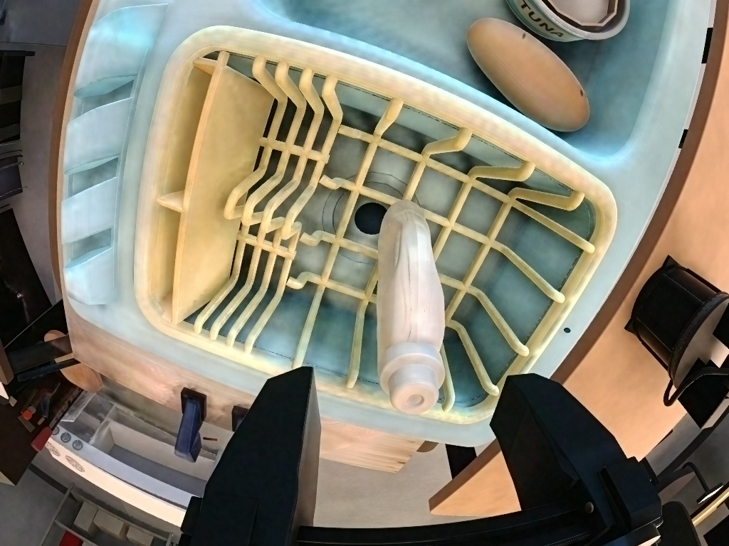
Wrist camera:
Compute the x-y correction (tool frame, no approach) needed to point the gripper at the blue clamp @ (196, 419). In cm, please. No need to be exact. Just the number. Count right and up as positive.

(-16, -16)

left or right for the brown potato

right

Relative to my fingertips, how far to the side is the yellow dish rack @ (204, 141)? In cm, please. No need to be exact. Just the number. Count right as positive.

-7

Is it the white bottle or the spot at (121, 229) that's closer to the gripper fingers?

white bottle

